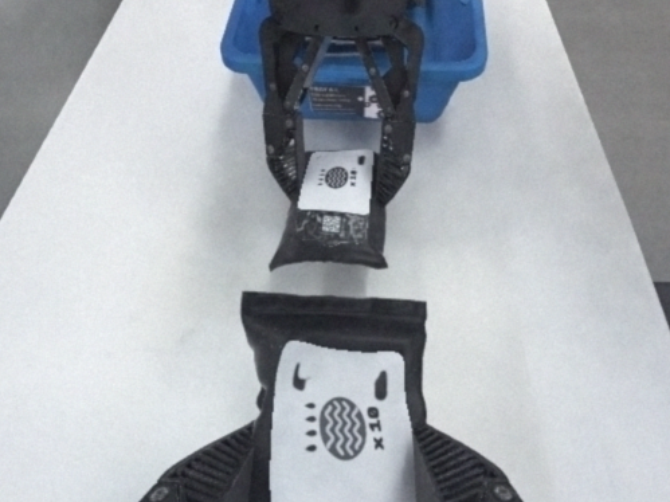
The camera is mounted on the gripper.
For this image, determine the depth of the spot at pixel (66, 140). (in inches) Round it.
I'd say 15 inches.
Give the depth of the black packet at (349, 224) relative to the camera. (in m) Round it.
Depth: 0.24 meters.
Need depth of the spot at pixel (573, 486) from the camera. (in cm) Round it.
It's roughly 19 centimeters from the lens.
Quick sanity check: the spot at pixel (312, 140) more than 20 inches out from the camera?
No.
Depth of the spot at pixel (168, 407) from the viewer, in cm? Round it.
It's about 23 centimeters away.
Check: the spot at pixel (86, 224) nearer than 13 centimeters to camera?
No.
